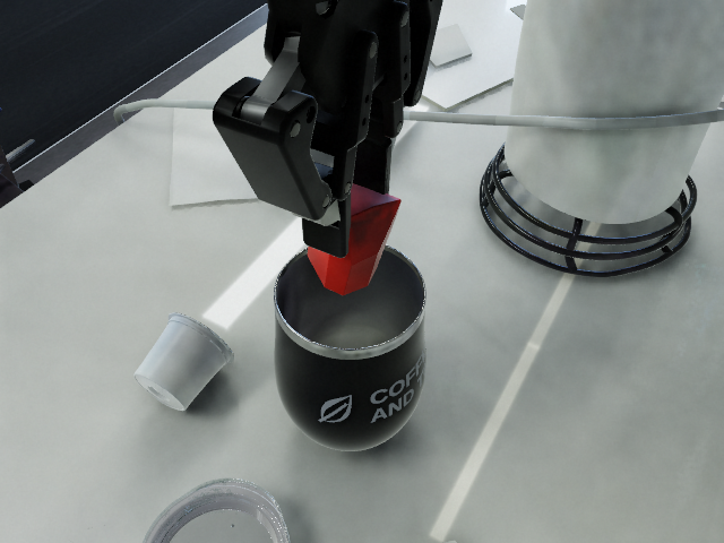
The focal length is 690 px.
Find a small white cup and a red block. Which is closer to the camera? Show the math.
Small white cup: pixel (191, 351), depth ≈ 42.3 cm
Red block: pixel (378, 225), depth ≈ 32.0 cm
Compare the depths: 32.0 < 42.3
Closer: red block
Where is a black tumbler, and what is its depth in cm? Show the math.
Position in the image: (336, 397)
Edges: (275, 347), (425, 347)
Span in the image = 425 - 275 = 150 px
Physical span ≈ 8.0 cm
Distance from the camera = focal length · physical span / span in the image = 690 · 8.0 / 150 = 36.8 cm
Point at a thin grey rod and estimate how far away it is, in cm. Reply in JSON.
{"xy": [696, 119], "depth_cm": 42.8}
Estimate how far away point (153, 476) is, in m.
0.411
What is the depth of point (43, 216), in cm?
57.0
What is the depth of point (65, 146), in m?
2.070
